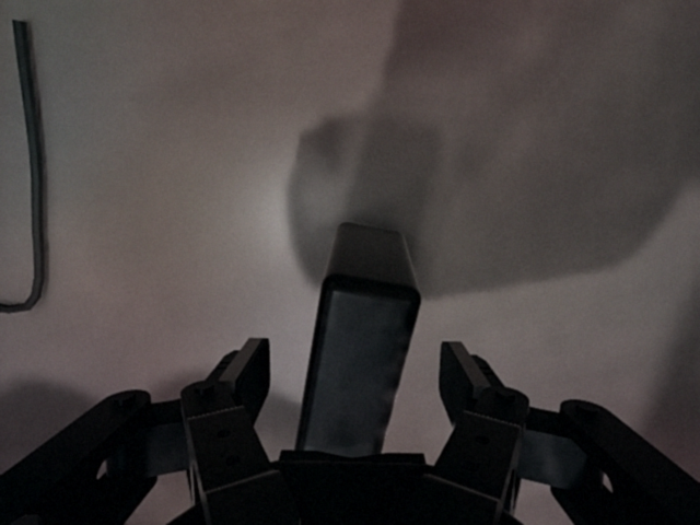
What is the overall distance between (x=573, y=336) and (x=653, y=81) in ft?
0.482

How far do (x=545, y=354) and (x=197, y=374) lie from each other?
0.755 ft

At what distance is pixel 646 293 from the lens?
0.244m

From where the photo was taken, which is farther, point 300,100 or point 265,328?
point 265,328

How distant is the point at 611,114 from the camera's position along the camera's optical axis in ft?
0.693

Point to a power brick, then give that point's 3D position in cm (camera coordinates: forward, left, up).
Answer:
[369,261], at (17.5, -0.8, 0.0)

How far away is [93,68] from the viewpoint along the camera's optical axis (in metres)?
0.214

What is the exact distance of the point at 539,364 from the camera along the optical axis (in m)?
0.264

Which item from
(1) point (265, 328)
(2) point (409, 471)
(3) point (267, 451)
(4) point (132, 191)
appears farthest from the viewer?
(3) point (267, 451)

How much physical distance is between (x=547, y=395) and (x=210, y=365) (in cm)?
22.6

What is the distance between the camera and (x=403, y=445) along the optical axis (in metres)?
0.292

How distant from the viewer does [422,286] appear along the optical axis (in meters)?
0.249

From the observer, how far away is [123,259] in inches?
9.87

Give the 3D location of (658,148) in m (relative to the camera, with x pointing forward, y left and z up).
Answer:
(0.216, -0.163, 0.060)

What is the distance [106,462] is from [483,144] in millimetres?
210

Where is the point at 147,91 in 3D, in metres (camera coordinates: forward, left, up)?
(0.217, 0.108, 0.091)

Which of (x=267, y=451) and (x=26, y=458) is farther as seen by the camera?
(x=267, y=451)

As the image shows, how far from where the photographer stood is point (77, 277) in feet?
0.841
